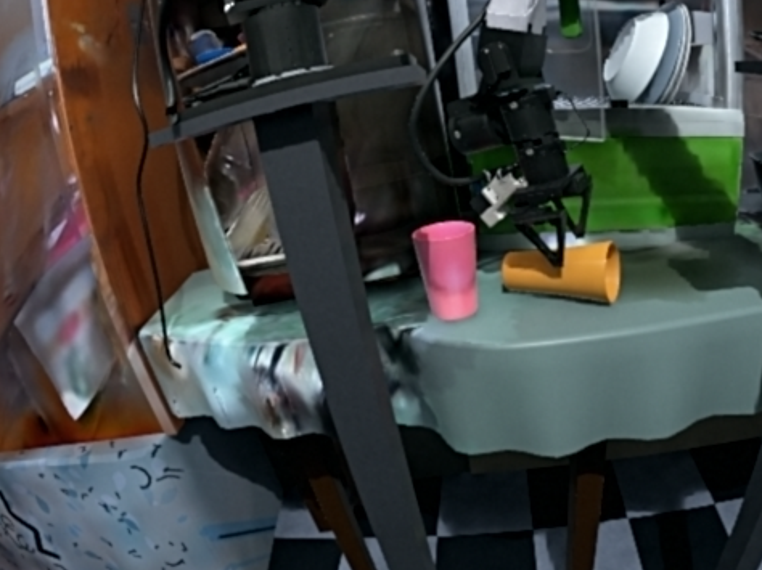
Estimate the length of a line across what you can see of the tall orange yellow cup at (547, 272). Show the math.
True span ≈ 15.6 cm
Endpoints: (501, 272), (618, 272)
Span in the image = 618 − 501 = 117 px
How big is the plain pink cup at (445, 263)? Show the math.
True span ≈ 12.6 cm
Endpoints: (442, 223), (450, 319)
Span in the image = √((450 − 442)² + (319 − 223)²) = 96 px
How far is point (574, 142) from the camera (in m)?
0.686
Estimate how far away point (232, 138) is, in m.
0.698
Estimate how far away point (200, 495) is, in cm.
100.6
